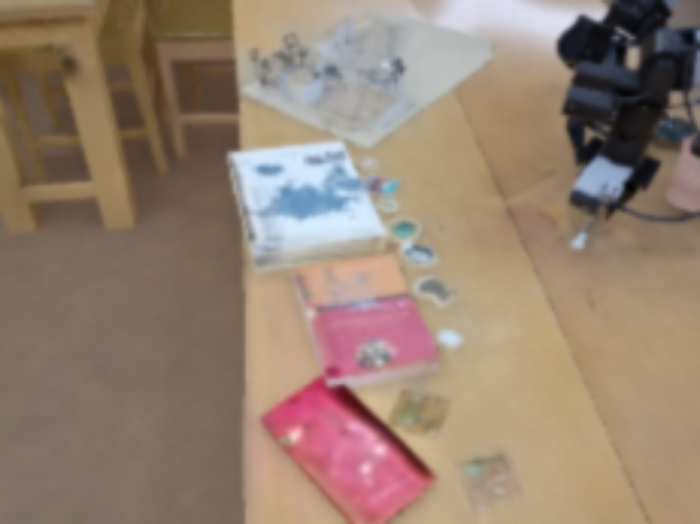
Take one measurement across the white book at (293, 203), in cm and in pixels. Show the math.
True span ≈ 21.2 cm
Opposite edges: (239, 213), (366, 191)
Span in the image = √((366 − 239)² + (213 − 191)²) = 129 px
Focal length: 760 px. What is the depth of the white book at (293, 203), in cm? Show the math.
Depth = focal length × true span / span in the image = 760 × 21.2 / 129 = 124.9 cm
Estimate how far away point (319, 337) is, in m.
1.040
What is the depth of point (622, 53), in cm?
124.5
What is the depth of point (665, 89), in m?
0.950
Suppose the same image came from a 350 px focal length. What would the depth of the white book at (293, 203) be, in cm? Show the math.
Depth = focal length × true span / span in the image = 350 × 21.2 / 129 = 57.5 cm
